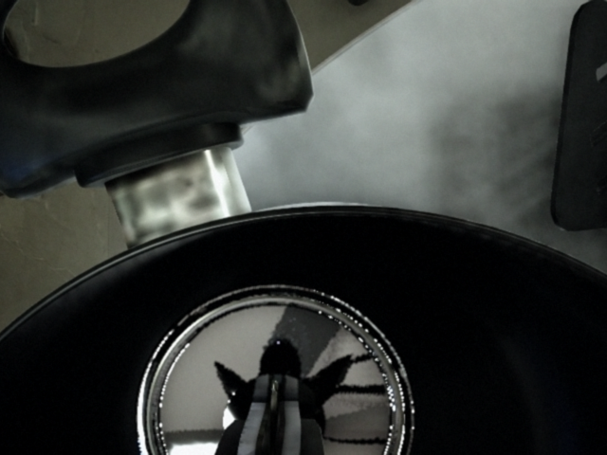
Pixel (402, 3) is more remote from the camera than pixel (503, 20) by 69.8 centimeters.
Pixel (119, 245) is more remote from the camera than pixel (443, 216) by 85.1 centimeters.
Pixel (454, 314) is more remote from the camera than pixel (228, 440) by 6.9 centimeters.
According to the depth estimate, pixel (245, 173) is 21.0 centimeters from the camera.
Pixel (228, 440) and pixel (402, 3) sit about 93.1 centimeters from each other.
